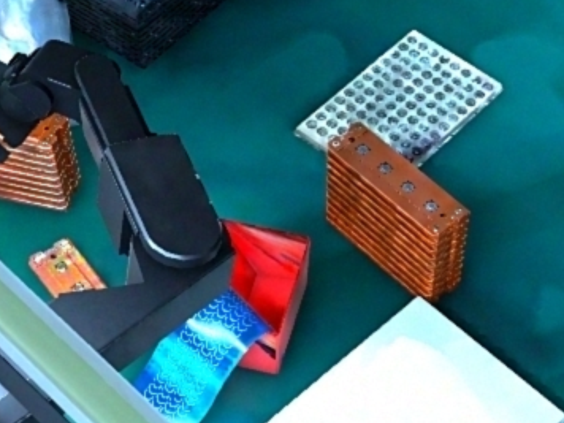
Kindly provide the distance between the point at column 472, row 60 and the point at column 438, row 309. Use centimetres. 44
Does the gap between the lens and the point at column 560, row 323 exceed 100 cm? Yes or no? Yes
Any idea how far the point at column 560, row 323 is from the point at column 95, row 209 in centimetres? 62
